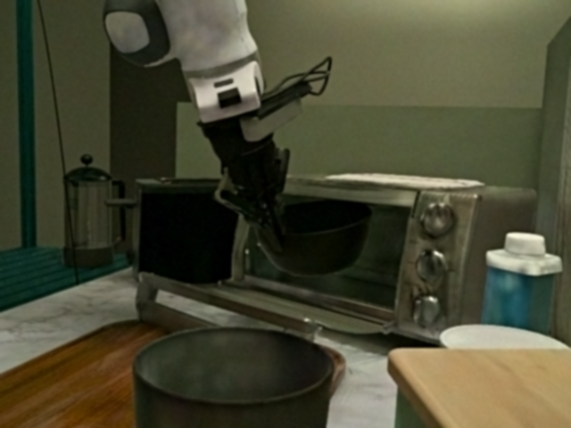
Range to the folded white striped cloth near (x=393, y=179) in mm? 809
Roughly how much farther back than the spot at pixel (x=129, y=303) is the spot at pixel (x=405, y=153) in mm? 266
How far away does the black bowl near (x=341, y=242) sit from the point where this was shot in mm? 753
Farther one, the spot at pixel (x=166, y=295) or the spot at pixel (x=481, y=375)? spot at pixel (x=166, y=295)
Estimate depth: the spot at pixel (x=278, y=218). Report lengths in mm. 753
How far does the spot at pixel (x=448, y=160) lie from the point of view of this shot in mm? 1152
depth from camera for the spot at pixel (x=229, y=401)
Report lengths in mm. 218
